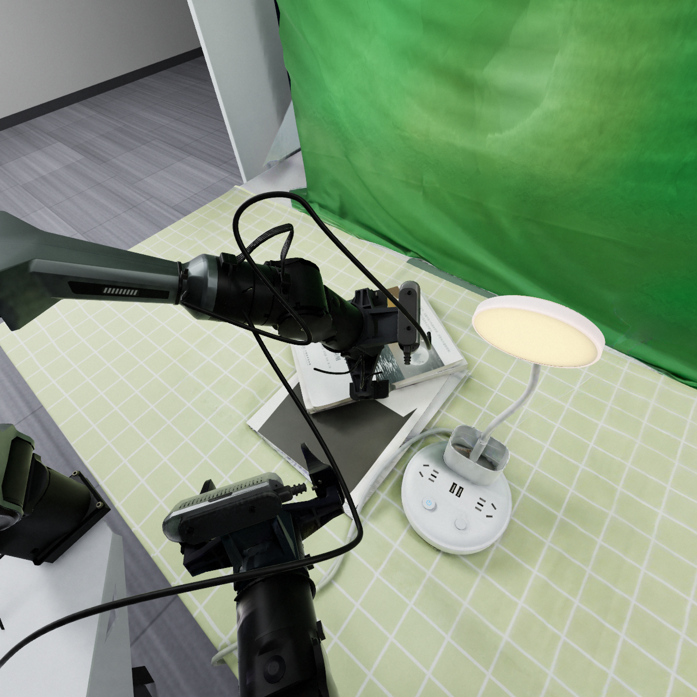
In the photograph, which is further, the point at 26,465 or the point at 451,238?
the point at 451,238

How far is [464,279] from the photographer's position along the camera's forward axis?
726mm

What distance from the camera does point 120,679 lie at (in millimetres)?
463

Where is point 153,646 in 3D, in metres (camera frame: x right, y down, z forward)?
(-0.538, 0.821, 1.022)

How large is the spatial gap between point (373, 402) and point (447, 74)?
1.576 ft

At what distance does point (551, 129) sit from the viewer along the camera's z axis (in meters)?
0.482

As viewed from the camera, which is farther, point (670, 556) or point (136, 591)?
point (136, 591)

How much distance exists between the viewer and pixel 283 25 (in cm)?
64.9

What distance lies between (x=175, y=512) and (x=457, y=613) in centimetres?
33.9

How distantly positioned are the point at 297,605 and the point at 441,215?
0.638 metres

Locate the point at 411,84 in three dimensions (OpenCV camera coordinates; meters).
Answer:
(0.096, -0.401, 0.563)

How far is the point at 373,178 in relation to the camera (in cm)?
73.6

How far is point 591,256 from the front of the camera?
55.7 cm

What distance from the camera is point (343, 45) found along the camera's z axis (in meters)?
0.593

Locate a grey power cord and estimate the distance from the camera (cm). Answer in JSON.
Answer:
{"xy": [372, 483], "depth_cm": 48.2}

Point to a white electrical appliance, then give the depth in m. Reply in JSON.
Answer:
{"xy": [472, 480], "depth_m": 0.463}

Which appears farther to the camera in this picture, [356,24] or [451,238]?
[451,238]

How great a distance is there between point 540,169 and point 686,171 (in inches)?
6.32

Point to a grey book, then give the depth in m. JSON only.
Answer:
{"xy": [430, 410], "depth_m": 0.563}

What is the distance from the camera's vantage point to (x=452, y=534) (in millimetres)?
436
